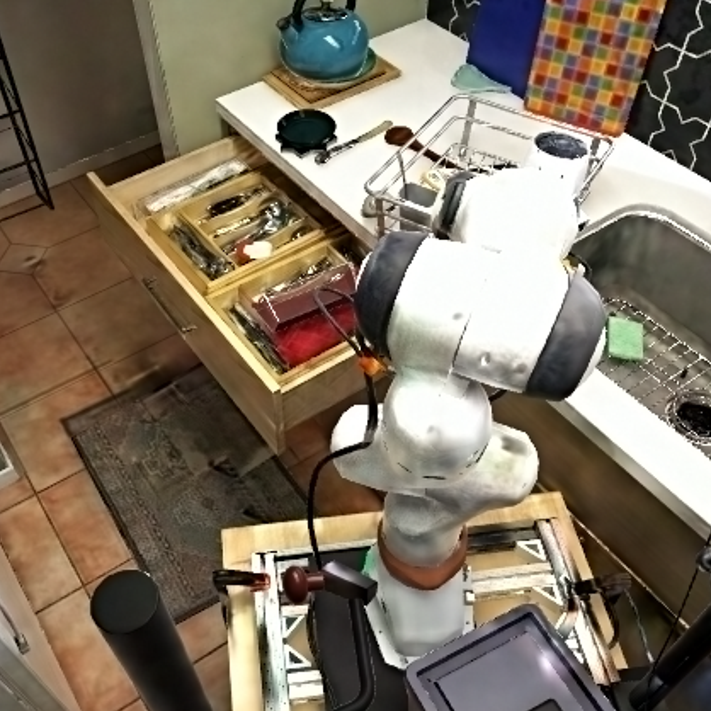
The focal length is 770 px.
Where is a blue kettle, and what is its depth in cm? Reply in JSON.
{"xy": [339, 48], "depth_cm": 173.0}
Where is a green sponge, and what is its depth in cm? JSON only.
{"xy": [631, 342], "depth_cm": 158.3}
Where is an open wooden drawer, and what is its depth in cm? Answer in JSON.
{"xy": [206, 342], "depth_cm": 156.0}
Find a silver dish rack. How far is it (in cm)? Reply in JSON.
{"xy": [466, 133], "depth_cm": 162.5}
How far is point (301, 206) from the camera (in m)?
1.804
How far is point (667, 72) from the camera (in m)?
1.535
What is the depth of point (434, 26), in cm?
202.2
